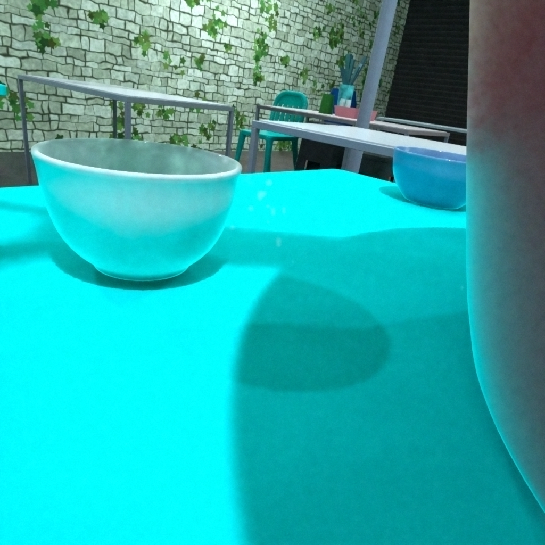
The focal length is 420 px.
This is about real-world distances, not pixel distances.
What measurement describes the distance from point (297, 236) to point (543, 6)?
204 millimetres

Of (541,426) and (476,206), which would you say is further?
(476,206)

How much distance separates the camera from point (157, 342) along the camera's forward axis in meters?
0.14

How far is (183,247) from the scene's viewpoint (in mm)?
165

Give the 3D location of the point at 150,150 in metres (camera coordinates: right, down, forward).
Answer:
(-0.062, -0.061, 0.213)

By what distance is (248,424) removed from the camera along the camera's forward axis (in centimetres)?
11.0

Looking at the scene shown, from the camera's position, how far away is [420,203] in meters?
0.41

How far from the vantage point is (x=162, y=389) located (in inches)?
4.67

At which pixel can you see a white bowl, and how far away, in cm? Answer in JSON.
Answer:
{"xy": [100, 215], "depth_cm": 14.8}

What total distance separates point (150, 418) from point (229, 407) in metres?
0.02

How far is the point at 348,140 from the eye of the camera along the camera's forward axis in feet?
4.08

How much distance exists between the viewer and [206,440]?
4.08 inches

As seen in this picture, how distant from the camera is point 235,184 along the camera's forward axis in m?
0.17

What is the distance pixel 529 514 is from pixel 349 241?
7.45 inches

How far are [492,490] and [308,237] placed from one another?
0.18m

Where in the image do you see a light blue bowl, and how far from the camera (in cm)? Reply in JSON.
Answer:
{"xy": [421, 176], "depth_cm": 38.5}

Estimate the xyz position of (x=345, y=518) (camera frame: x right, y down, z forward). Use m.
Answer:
(0.015, 0.052, 0.089)

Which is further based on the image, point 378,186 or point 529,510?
point 378,186

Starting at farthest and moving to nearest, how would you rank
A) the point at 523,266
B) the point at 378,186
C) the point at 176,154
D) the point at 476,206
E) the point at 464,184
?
the point at 378,186 → the point at 464,184 → the point at 176,154 → the point at 476,206 → the point at 523,266
